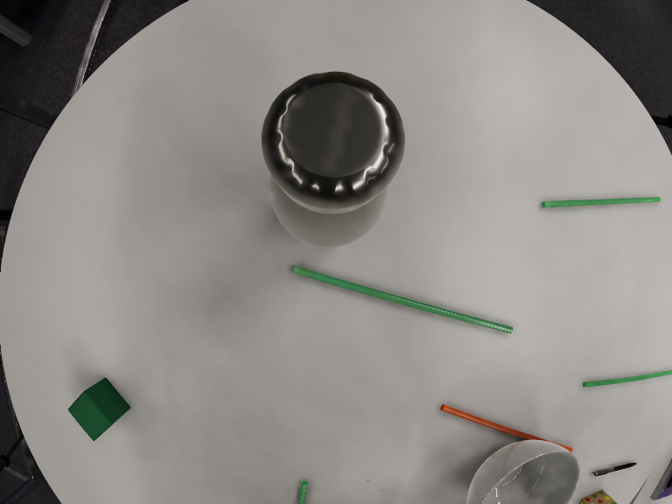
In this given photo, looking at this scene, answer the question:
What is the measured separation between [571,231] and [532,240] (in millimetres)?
64

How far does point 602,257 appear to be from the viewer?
35.6 centimetres

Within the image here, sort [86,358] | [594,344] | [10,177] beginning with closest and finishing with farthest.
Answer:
[86,358] < [594,344] < [10,177]

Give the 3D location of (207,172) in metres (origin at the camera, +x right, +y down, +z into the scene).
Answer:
(-0.134, -0.083, 0.336)

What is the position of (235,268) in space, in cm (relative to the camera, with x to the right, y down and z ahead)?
(-10.2, 1.6, 34.1)

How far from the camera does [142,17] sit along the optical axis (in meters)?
1.019

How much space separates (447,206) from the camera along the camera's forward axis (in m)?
0.346

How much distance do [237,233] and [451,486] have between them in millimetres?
411

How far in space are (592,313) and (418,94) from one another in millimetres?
352

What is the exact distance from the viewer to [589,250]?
355 mm

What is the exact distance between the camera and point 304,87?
89 millimetres

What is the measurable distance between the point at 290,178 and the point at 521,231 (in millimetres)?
341

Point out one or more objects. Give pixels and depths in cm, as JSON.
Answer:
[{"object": "green stick", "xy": [323, 277], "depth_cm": 33.6}, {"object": "orange stick", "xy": [445, 408], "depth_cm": 34.6}, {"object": "green cube", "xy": [98, 418], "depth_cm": 29.0}]

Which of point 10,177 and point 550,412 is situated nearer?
point 550,412

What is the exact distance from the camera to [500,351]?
0.354 m

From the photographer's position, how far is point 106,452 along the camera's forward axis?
0.342m

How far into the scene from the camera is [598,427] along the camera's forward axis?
1.204 feet
